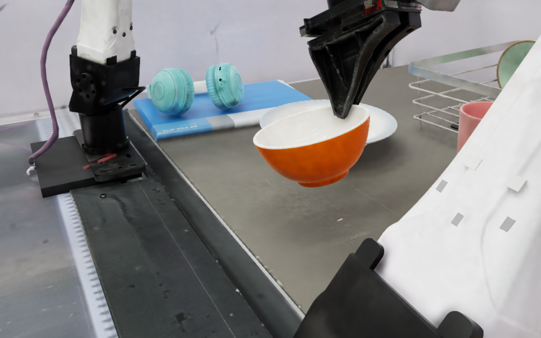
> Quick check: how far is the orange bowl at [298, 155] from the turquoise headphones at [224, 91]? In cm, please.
About 45.3 cm, straight-line.
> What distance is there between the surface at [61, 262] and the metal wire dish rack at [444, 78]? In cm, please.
About 56.7 cm apart.
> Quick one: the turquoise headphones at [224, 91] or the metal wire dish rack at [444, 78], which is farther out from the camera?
The turquoise headphones lies farther out.
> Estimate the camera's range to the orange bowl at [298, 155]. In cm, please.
44.4 cm or so.
